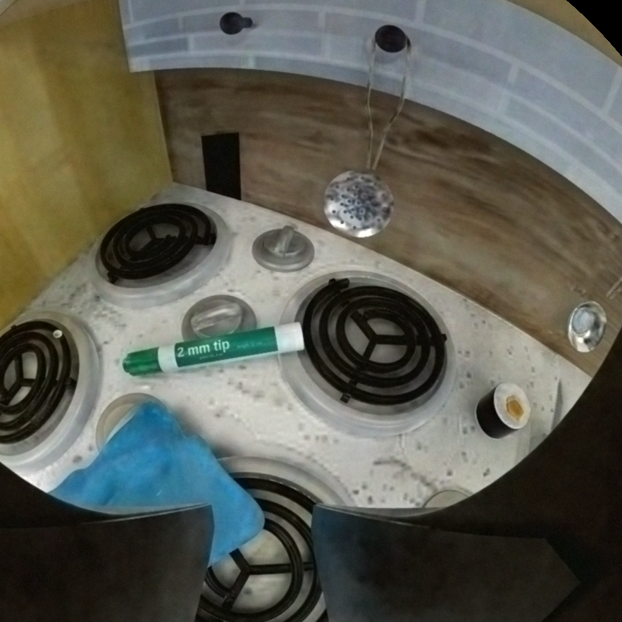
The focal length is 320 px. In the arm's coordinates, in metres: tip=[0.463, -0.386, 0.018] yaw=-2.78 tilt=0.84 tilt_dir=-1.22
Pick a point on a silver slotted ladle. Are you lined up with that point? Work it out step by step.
Silver slotted ladle: at (331, 189)
Where the gripper would land if it went straight down: (262, 517)
Gap right in the image ~ 0.047 m
Gap up in the image ~ 0.194 m
Image right, in the arm's axes = (cos(yaw), sin(yaw)) = (cos(-2.78), sin(-2.78)) = (-0.935, -0.354)
Image up, in the arm's axes = (-sin(yaw), cos(yaw)) = (0.354, -0.935)
Move = gap right * image right + gap up * image up = 0.047 * (-0.935, -0.354) + 0.194 * (0.354, -0.935) = (0.025, -0.198) m
Target = tip + move = (0.463, -0.386) + (0.025, -0.198) = (0.488, -0.584) m
Distance to move = sqrt(0.025**2 + (-0.198)**2) = 0.200 m
Lined up (within 0.02 m)? 0.200 >= 0.02, so no
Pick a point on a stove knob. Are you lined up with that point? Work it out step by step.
Stove knob: at (292, 242)
Where the gripper would land if it went straight down: (262, 517)
Gap right in the image ~ 0.025 m
Gap up in the image ~ 0.208 m
Image right, in the arm's axes = (cos(yaw), sin(yaw)) = (cos(-2.78), sin(-2.78)) = (-0.935, -0.354)
Image up, in the arm's axes = (-sin(yaw), cos(yaw)) = (0.354, -0.935)
Move = gap right * image right + gap up * image up = 0.025 * (-0.935, -0.354) + 0.208 * (0.354, -0.935) = (0.050, -0.203) m
Target = tip + move = (0.463, -0.386) + (0.050, -0.203) = (0.513, -0.589) m
Distance to move = sqrt(0.050**2 + (-0.203)**2) = 0.209 m
Lined up (within 0.02 m)? 0.209 >= 0.02, so no
